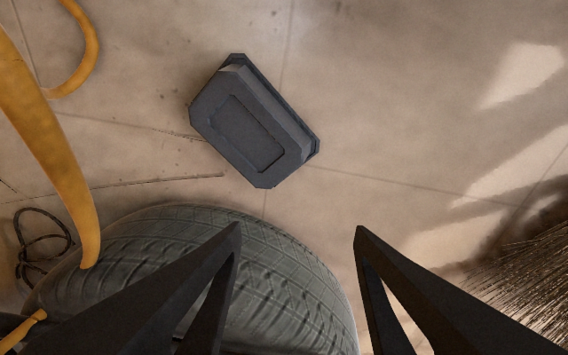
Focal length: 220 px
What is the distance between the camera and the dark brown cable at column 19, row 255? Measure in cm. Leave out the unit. 55.8
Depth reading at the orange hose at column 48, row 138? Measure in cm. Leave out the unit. 10.4
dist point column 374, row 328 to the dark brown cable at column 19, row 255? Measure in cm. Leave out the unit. 85.3
